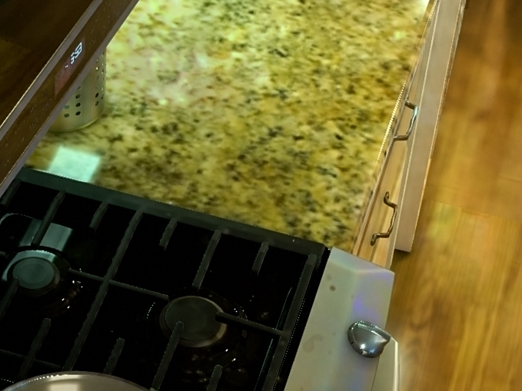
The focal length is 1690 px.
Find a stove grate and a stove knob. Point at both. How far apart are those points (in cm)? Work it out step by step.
Stove grate: pixel (120, 197), depth ≈ 213.6 cm
Stove knob: pixel (370, 336), depth ≈ 197.9 cm
Offset in the image plane ≈ 33.2 cm
Depth offset = 213.6 − 197.9 = 15.7 cm
Straight-line distance = √(offset in the image plane² + depth offset²) = √(33.2² + 15.7²) = 36.7 cm
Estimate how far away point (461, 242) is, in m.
3.366
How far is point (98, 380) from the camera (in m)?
1.851
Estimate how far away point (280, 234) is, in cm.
209.8
